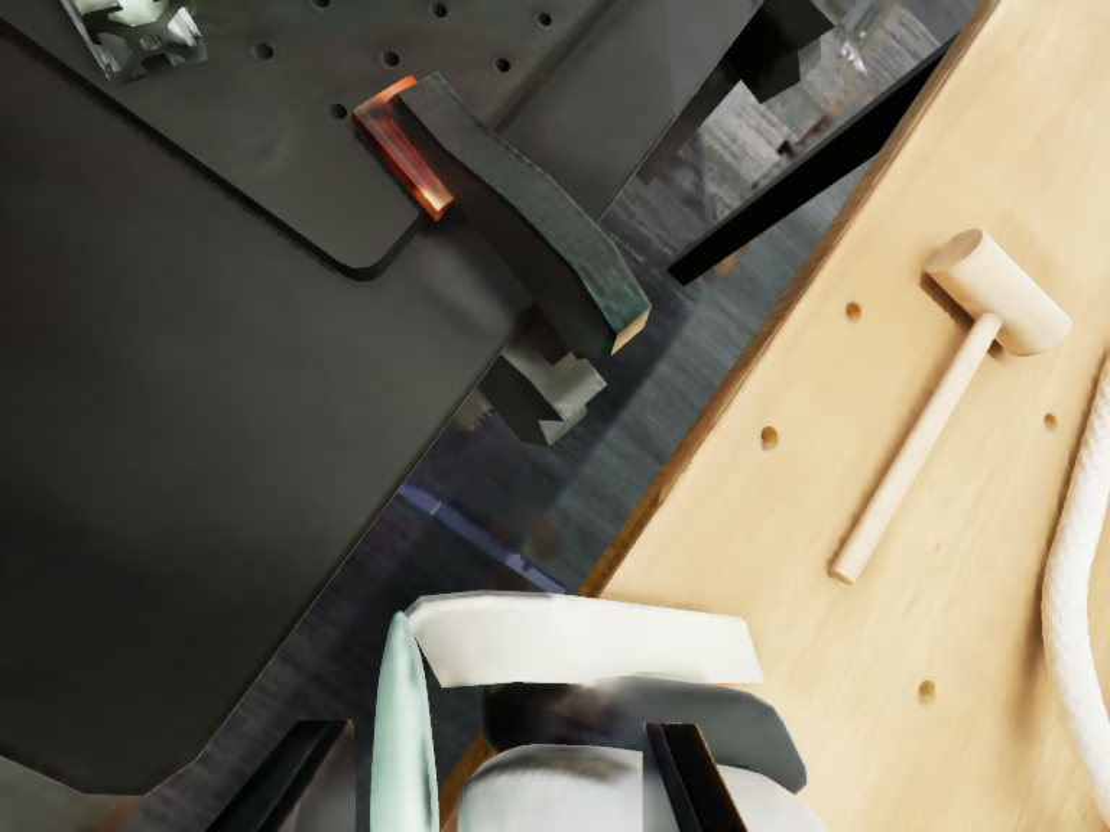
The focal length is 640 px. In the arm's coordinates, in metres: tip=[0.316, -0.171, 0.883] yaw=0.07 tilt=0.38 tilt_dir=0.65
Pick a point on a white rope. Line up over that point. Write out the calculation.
White rope: at (1094, 484)
Going straight down, the gripper lands at: (356, 548)
Error right in the picture ≈ 0.331 m
Error up in the picture ≈ 0.055 m
Picture right, in the arm's axes = (cos(yaw), sin(yaw)) = (cos(0.07), sin(0.07)) = (0.998, 0.070)
Picture up, in the arm's axes = (-sin(yaw), cos(yaw)) = (-0.070, 0.998)
Move = error right * picture right + error up * picture up = 0.331 * (0.998, 0.070) + 0.055 * (-0.070, 0.998) = (0.326, 0.078) m
Goal = tip + move = (0.316, -0.171) + (0.326, 0.078) = (0.642, -0.093) m
Distance to move = sqrt(0.326^2 + 0.078^2) = 0.335 m
Already lined up (within 0.02 m)? 0.335 >= 0.02, so no
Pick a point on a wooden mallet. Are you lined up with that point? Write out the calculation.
Wooden mallet: at (1010, 301)
Going straight down, the gripper lands at: (356, 548)
Error right in the picture ≈ 0.268 m
Error up in the picture ≈ 0.138 m
Picture right, in the arm's axes = (cos(yaw), sin(yaw)) = (cos(0.07), sin(0.07)) = (0.998, 0.070)
Picture up, in the arm's axes = (-sin(yaw), cos(yaw)) = (-0.070, 0.998)
Move = error right * picture right + error up * picture up = 0.268 * (0.998, 0.070) + 0.138 * (-0.070, 0.998) = (0.258, 0.156) m
Goal = tip + move = (0.316, -0.171) + (0.258, 0.156) = (0.574, -0.015) m
Distance to move = sqrt(0.258^2 + 0.156^2) = 0.301 m
Lined up (within 0.02 m)? 0.301 >= 0.02, so no
